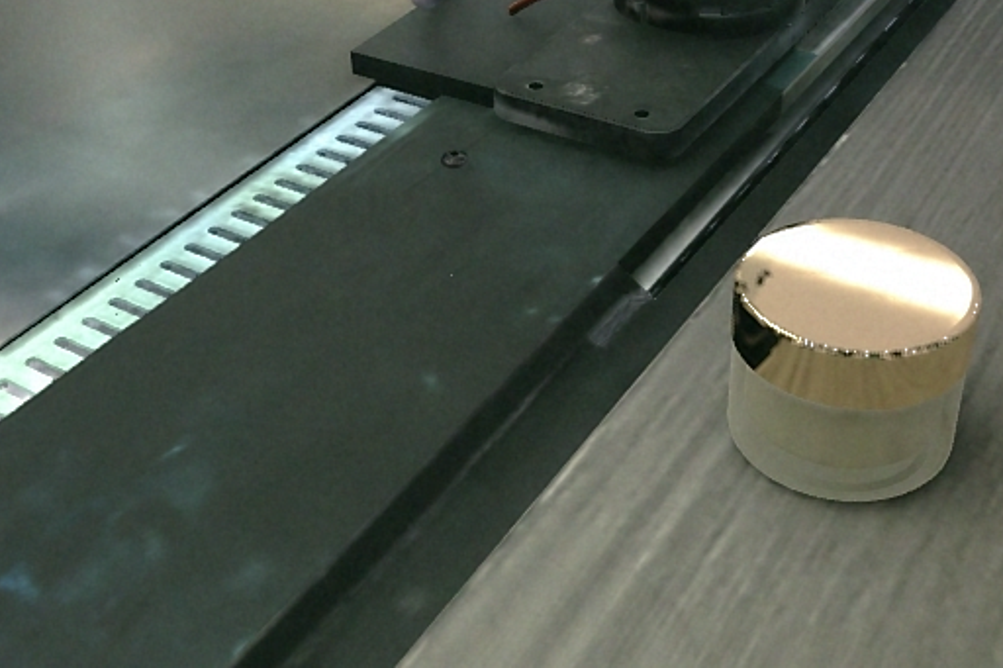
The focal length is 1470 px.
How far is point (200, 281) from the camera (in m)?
0.436
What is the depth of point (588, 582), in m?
0.331
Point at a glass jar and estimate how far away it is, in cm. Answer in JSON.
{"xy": [880, 465], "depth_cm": 33.7}
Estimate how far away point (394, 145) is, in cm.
49.5
